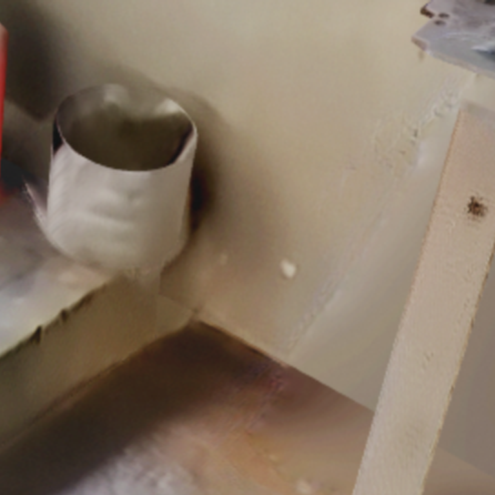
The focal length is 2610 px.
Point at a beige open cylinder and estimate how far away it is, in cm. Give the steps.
Position in the image: (110, 162)
Edge pixels: (109, 267), (130, 85)
Size in pixels = √((130 - 109)² + (267 - 85)²) = 183 px
Real size ≈ 21.2 cm
Depth = focal length × real size / size in pixels = 2610 × 21.2 / 183 = 302.4 cm
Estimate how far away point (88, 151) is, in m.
2.979
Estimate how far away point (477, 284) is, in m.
2.141
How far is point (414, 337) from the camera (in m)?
2.200
